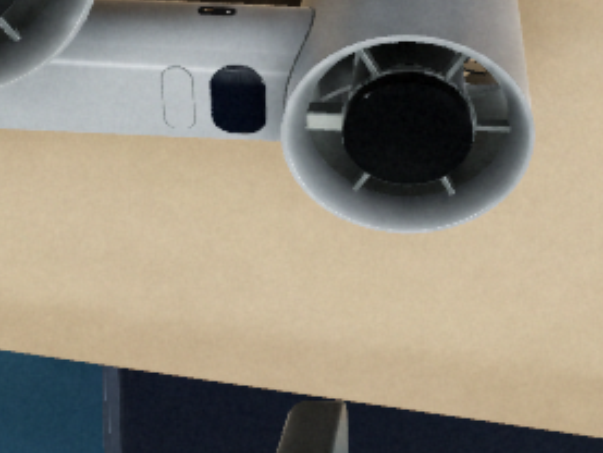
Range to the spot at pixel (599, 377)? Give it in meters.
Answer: 0.464 meters
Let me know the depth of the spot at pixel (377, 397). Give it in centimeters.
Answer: 45.6 centimeters
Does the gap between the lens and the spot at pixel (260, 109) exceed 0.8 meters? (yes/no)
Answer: No
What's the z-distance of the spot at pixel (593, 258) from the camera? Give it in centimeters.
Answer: 42.3 centimeters
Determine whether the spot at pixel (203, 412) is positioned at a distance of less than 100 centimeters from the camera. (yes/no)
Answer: Yes
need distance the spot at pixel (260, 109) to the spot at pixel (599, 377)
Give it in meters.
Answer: 0.200 meters
